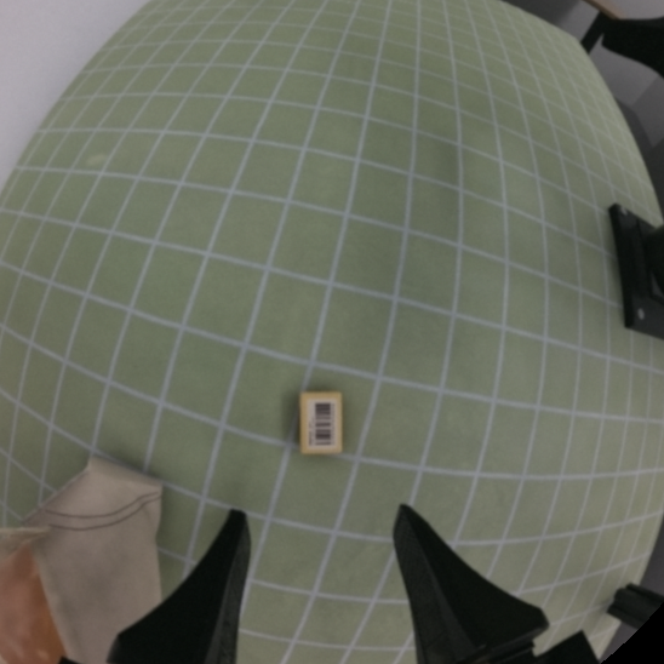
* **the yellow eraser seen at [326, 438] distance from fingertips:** 0.06 m.
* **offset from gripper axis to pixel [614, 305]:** 0.26 m to the right, 0.05 m up.
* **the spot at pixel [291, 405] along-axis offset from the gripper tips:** 0.08 m.
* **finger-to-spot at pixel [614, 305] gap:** 0.29 m.
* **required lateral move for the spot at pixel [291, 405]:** Left.
